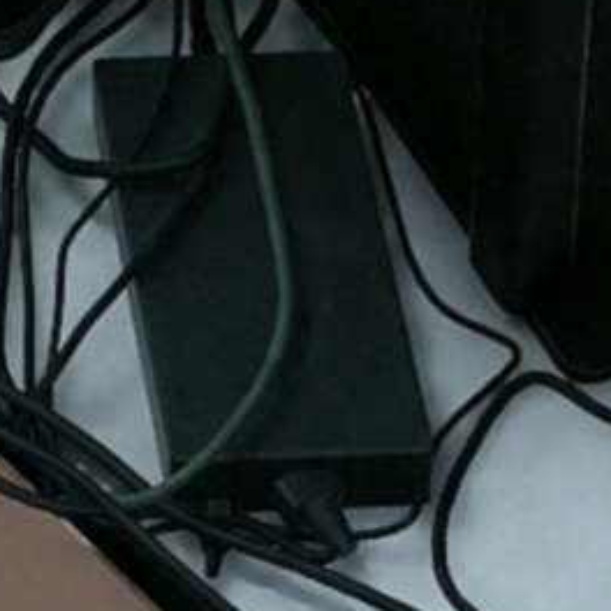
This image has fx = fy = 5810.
The surface at (x=26, y=501) is at a depth of 6 ft.
The surface at (x=24, y=313) lies at roughly 6 ft from the camera.
From the viewpoint of this photo, the surface at (x=107, y=357) is 6 ft away.
Along the camera's viewing axis, the surface at (x=362, y=179) is 6 ft out.
Measured from the camera, the surface at (x=140, y=144) is 6 ft away.
